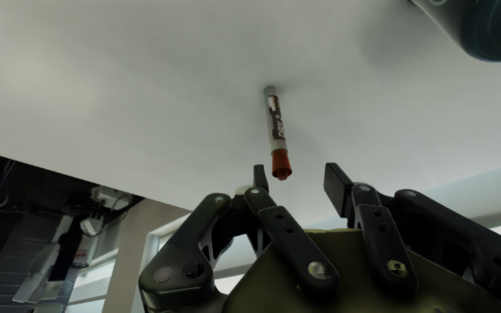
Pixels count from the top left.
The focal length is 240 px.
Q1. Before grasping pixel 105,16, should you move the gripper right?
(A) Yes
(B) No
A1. (B)

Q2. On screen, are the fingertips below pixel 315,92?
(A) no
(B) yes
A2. (B)

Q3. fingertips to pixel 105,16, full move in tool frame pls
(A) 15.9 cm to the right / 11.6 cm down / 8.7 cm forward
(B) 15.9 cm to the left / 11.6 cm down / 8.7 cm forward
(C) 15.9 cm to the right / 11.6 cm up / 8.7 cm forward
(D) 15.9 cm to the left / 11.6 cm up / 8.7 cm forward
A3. (D)

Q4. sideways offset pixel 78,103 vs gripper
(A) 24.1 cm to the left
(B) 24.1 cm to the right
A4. (A)

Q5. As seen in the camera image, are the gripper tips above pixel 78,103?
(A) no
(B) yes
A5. (A)

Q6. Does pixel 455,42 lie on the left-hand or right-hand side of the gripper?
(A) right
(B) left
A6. (A)

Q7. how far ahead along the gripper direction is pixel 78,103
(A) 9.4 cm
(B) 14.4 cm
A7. (B)

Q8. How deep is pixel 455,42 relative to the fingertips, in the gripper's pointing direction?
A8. 1.0 cm.

